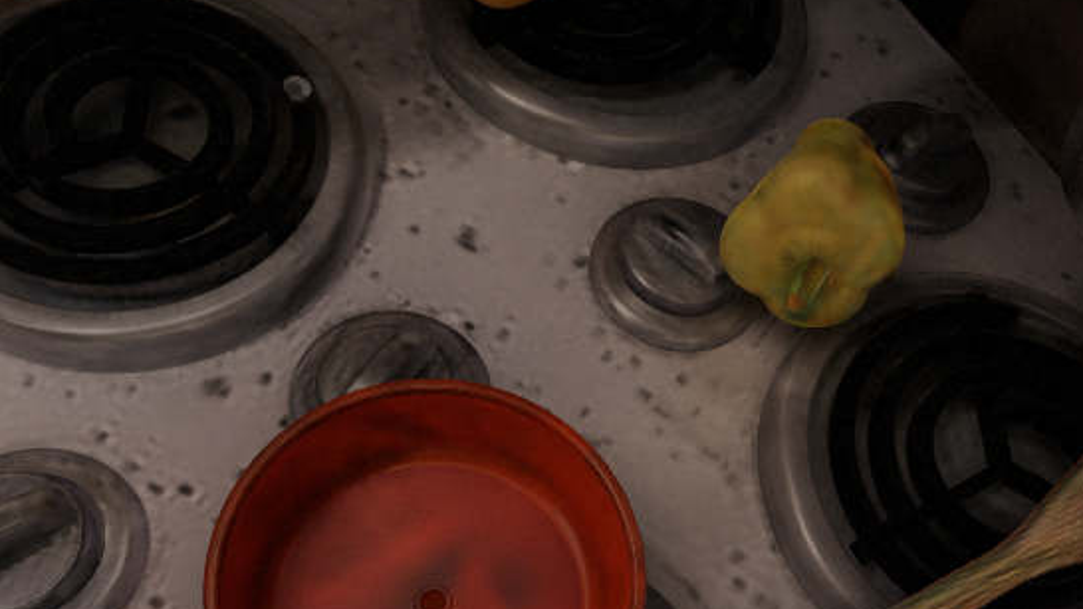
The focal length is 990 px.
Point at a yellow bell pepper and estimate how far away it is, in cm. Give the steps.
Pixel: (838, 221)
Edge pixels: (763, 301), (884, 163)
Span in the image = √((884 - 763)² + (301 - 163)²) = 184 px
Physical span ≈ 5.0 cm
Depth = focal length × physical span / span in the image = 990 × 5.0 / 184 = 26.9 cm
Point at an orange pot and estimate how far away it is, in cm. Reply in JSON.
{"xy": [461, 600], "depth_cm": 22.9}
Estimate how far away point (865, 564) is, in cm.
26.4
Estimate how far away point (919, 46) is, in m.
0.361
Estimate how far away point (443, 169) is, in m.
0.307
